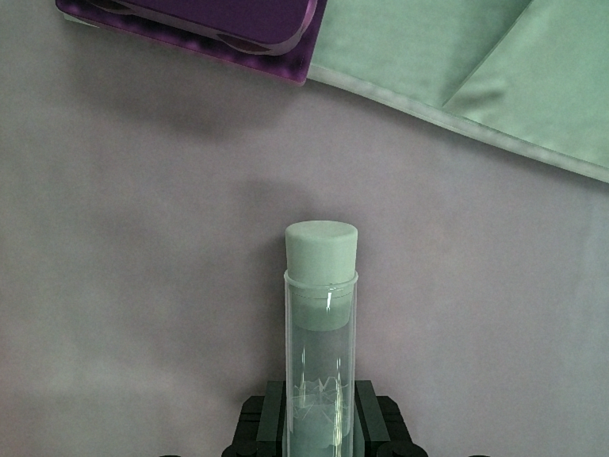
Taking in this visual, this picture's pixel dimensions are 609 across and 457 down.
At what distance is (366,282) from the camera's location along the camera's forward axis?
159 millimetres

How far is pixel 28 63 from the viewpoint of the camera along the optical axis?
5.62 inches

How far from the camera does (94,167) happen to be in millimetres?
149

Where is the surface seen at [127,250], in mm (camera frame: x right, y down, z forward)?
(-56, 7, 155)

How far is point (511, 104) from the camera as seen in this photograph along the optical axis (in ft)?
0.45

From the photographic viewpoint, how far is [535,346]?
0.541 ft

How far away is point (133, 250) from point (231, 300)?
0.04 metres

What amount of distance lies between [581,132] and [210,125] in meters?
0.11

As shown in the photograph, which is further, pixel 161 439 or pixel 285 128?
pixel 161 439

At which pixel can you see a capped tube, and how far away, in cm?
(320, 314), 13.0 cm

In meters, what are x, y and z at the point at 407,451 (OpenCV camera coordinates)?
(0.024, 0.052, 0.114)

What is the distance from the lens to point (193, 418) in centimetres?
16.8

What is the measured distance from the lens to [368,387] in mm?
151

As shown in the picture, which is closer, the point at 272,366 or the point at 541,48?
the point at 541,48

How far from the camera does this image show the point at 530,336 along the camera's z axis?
16.4cm

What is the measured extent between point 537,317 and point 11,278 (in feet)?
0.56

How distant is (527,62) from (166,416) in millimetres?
157

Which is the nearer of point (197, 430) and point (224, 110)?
point (224, 110)
